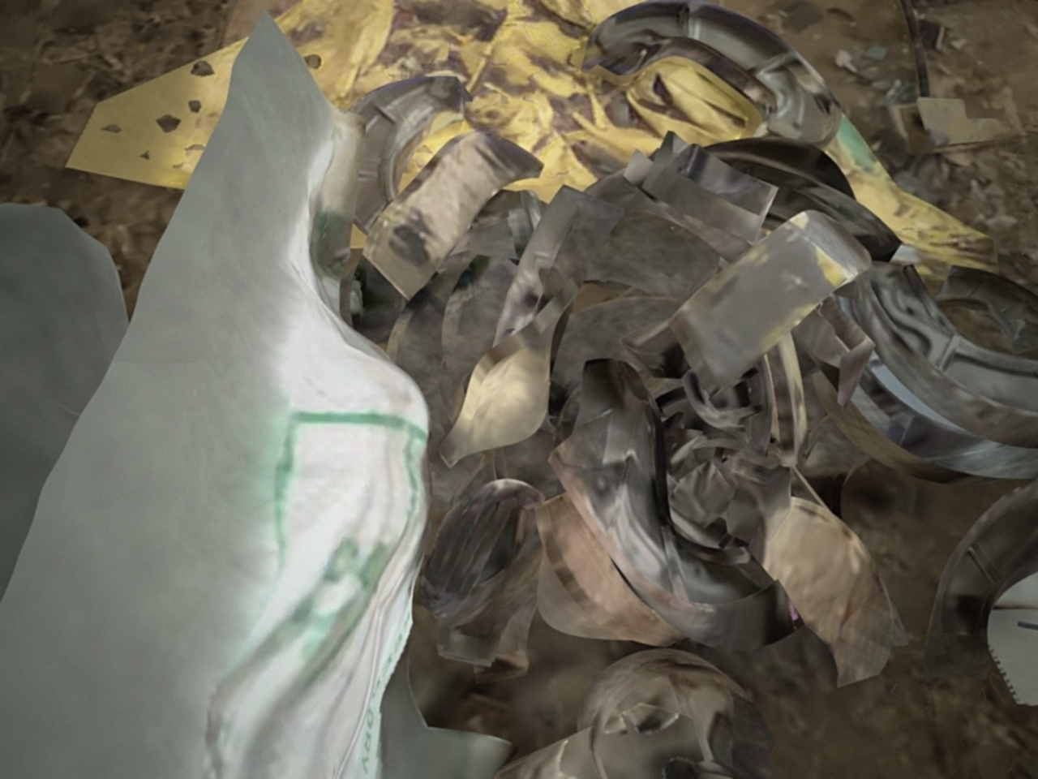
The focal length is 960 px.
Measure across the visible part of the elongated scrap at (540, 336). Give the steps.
Actual size ≈ 10.7 cm
Opposite edges: (491, 448), (601, 199)
Size in pixels = √((601 − 491)² + (448 − 199)²) = 272 px
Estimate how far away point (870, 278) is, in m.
0.42
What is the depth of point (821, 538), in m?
0.39
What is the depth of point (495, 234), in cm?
41.1
